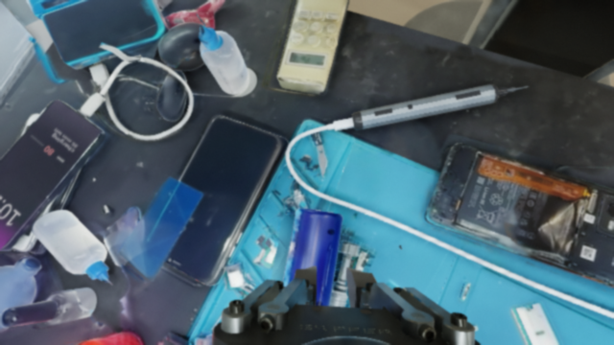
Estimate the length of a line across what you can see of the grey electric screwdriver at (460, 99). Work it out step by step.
True span ~ 15.8 cm
Edges: (353, 121), (528, 86)
Span in the image = sqrt((528 - 353)**2 + (121 - 86)**2) = 178 px
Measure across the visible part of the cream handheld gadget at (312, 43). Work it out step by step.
True span ~ 5.2 cm
Edges: (287, 37), (337, 49)
Span in the image = sqrt((337 - 287)**2 + (49 - 37)**2) = 51 px
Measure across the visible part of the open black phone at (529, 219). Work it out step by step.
True span ~ 7.6 cm
Edges: (517, 254), (548, 168)
Span in the image = sqrt((548 - 517)**2 + (254 - 168)**2) = 91 px
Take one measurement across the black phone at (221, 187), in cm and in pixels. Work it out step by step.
True span ~ 14.9 cm
Edges: (179, 270), (253, 126)
Span in the image = sqrt((253 - 179)**2 + (270 - 126)**2) = 162 px
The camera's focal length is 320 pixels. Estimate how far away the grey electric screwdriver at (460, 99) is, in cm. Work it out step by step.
Depth = focal length * true span / span in the image = 320 * 15.8 / 178 = 28.4 cm
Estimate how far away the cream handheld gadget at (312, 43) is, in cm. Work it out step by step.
Depth = focal length * true span / span in the image = 320 * 5.2 / 51 = 32.6 cm
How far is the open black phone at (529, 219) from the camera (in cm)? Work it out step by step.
Depth = focal length * true span / span in the image = 320 * 7.6 / 91 = 26.7 cm
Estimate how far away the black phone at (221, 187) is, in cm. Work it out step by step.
Depth = focal length * true span / span in the image = 320 * 14.9 / 162 = 29.4 cm
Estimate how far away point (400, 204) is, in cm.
28.3
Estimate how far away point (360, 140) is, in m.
0.302
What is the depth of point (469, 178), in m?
0.272
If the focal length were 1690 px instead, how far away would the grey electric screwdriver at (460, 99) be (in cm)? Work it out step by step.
Depth = focal length * true span / span in the image = 1690 * 15.8 / 178 = 150.0 cm
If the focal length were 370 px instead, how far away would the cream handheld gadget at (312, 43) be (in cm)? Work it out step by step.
Depth = focal length * true span / span in the image = 370 * 5.2 / 51 = 37.7 cm
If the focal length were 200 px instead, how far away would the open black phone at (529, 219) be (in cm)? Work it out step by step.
Depth = focal length * true span / span in the image = 200 * 7.6 / 91 = 16.7 cm
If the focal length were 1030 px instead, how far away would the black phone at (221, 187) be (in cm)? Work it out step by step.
Depth = focal length * true span / span in the image = 1030 * 14.9 / 162 = 94.7 cm
